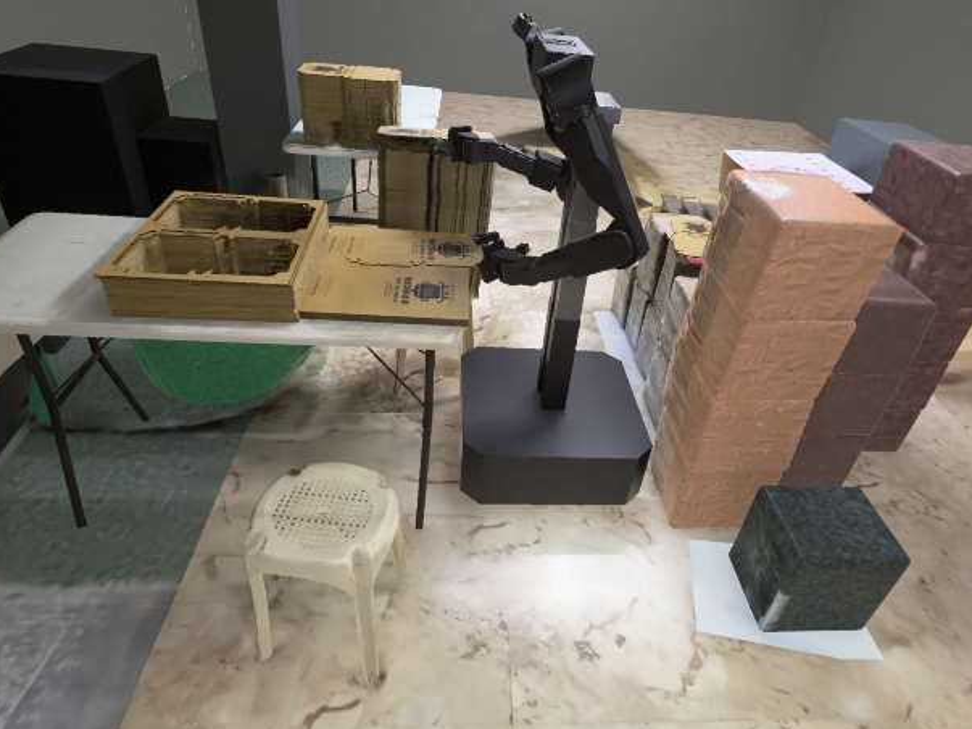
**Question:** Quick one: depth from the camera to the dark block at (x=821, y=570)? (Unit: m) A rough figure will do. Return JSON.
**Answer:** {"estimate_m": 1.6}

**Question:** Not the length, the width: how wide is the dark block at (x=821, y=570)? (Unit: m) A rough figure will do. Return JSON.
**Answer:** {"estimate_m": 0.5}

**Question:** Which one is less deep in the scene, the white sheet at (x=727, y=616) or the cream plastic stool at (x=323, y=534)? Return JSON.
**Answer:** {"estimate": "cream plastic stool"}

